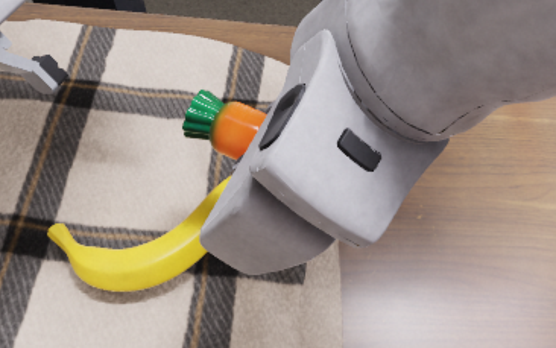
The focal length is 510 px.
the depth at the orange toy carrot at pixel (213, 119)?
a) 16.5 cm b) 7.7 cm c) 35.3 cm
Answer: c) 35.3 cm
need distance the orange toy carrot at pixel (213, 119) to the yellow toy banana at pixel (149, 263)
a) 13.9 cm b) 6.8 cm c) 3.3 cm d) 1.6 cm
Answer: a) 13.9 cm
I need to know which is nearer the camera, the yellow toy banana at pixel (149, 263) or the point at (520, 25).
a) the point at (520, 25) b) the yellow toy banana at pixel (149, 263)
Answer: a) the point at (520, 25)
depth from camera for the point at (318, 85)
a) 20.9 cm b) 35.4 cm c) 7.3 cm d) 12.3 cm
Answer: a) 20.9 cm
Which is the more distant of the point at (131, 26) and the point at (427, 50)?
a) the point at (131, 26) b) the point at (427, 50)
Answer: a) the point at (131, 26)
